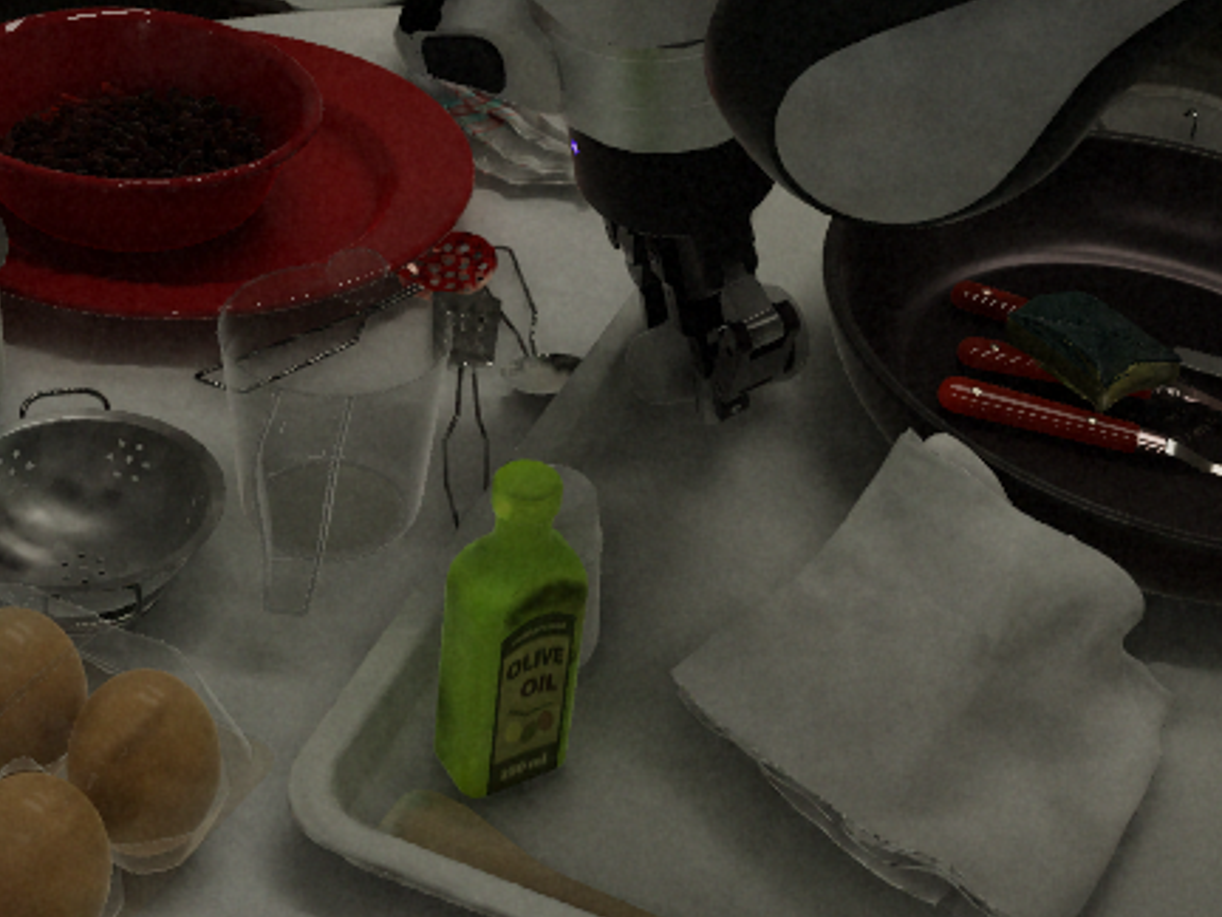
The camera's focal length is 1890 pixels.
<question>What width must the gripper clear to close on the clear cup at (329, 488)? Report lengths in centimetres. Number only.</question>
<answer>7</answer>
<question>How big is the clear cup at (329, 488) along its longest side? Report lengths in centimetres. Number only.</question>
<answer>11</answer>
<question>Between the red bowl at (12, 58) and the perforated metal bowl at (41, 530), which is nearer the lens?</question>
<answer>perforated metal bowl</answer>
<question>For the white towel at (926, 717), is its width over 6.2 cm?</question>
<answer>Yep.</answer>
